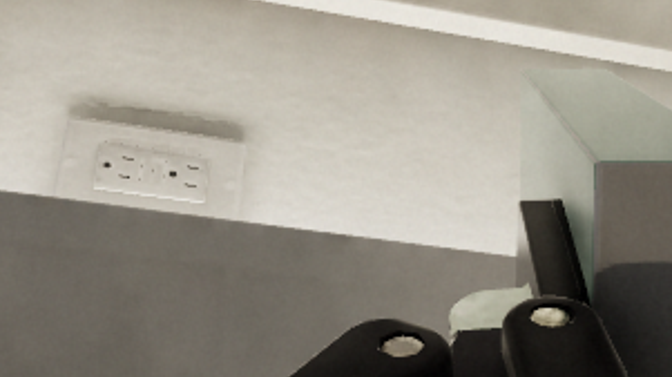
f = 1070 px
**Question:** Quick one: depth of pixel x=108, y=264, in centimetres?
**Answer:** 30.2 centimetres.

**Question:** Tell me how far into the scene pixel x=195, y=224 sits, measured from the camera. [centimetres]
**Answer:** 31.2 centimetres.

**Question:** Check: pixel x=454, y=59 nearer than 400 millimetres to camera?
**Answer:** No.

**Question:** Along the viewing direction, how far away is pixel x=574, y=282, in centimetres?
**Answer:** 14.0 centimetres.

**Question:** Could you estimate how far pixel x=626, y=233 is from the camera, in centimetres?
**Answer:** 13.0 centimetres.

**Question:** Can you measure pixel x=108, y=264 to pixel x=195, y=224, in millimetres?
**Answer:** 27 millimetres.

